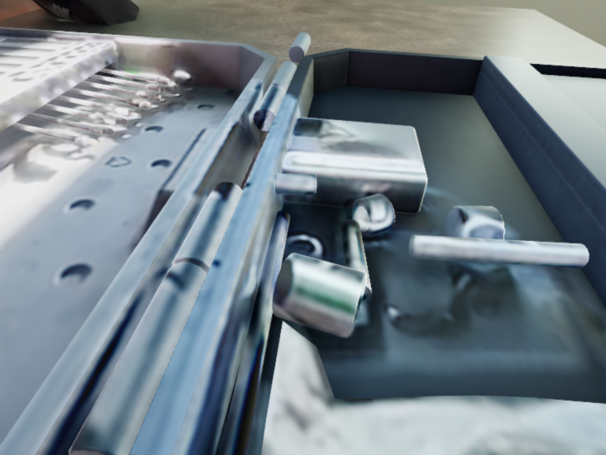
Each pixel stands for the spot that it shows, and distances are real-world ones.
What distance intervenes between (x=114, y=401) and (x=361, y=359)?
85 mm

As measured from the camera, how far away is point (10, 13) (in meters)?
0.685

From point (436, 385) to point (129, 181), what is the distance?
0.216 m

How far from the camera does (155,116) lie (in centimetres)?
33.7

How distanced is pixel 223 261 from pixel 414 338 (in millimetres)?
80

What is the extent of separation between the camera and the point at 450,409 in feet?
0.349

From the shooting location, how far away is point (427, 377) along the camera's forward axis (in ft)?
0.463

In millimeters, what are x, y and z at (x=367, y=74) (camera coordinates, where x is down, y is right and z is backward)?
(-145, 61, -373)

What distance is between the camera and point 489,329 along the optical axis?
0.159m

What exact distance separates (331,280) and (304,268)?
1.1 centimetres

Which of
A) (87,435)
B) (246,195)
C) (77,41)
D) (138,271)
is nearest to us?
(87,435)

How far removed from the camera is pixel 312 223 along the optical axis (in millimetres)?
209

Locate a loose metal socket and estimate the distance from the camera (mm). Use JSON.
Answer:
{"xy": [381, 208], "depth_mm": 191}

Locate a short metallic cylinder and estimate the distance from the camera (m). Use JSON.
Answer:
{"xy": [297, 282], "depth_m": 0.143}

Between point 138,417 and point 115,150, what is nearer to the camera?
point 138,417

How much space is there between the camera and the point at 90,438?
0.287 feet

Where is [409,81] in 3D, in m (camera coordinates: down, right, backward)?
(-0.138, 0.101, -0.373)

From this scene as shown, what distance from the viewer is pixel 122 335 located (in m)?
0.123

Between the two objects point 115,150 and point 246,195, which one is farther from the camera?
point 115,150
